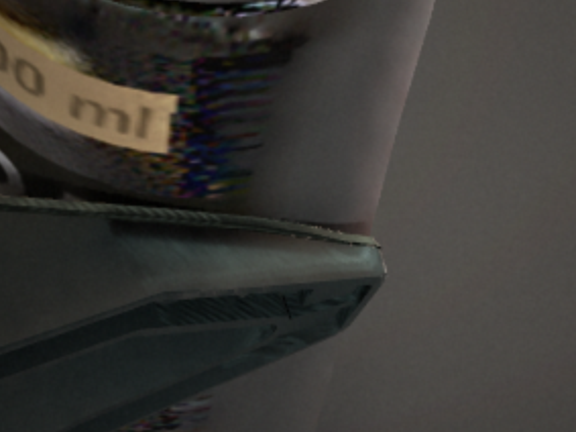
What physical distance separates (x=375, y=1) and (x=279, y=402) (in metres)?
0.095

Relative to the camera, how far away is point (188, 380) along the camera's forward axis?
35.2 cm

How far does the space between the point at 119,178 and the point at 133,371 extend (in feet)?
0.089

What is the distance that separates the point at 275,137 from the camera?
0.320 meters

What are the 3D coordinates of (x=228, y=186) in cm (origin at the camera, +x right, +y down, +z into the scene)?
(-0.6, -0.3, 32.8)

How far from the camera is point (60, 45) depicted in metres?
0.305

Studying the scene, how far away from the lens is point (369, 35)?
31.0 cm

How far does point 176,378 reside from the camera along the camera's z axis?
13.56 inches

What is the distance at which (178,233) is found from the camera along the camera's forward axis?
0.326 m

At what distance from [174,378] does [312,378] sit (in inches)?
2.02

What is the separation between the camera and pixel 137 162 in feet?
1.058

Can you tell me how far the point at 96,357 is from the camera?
0.345m

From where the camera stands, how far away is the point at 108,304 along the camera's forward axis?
313 mm

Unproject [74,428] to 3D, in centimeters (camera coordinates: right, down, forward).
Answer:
(-2.3, 2.3, 35.0)

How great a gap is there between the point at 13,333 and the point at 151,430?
0.270ft

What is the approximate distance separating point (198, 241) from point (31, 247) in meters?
0.023

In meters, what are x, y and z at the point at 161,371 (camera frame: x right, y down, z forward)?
(-0.013, 0.016, 0.345)
